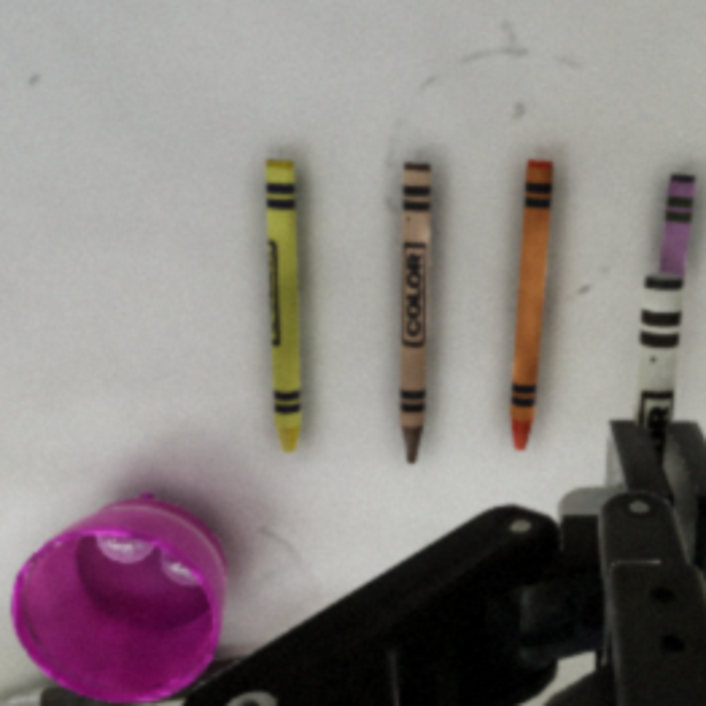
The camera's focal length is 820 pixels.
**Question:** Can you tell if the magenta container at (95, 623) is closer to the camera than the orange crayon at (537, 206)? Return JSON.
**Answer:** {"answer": false}

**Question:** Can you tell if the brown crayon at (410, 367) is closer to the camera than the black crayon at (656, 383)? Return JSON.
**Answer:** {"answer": false}

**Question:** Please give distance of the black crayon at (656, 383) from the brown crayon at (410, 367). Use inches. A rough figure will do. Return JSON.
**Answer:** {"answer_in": 4}

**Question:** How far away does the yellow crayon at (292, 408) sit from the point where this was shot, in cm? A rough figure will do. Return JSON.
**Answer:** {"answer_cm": 26}

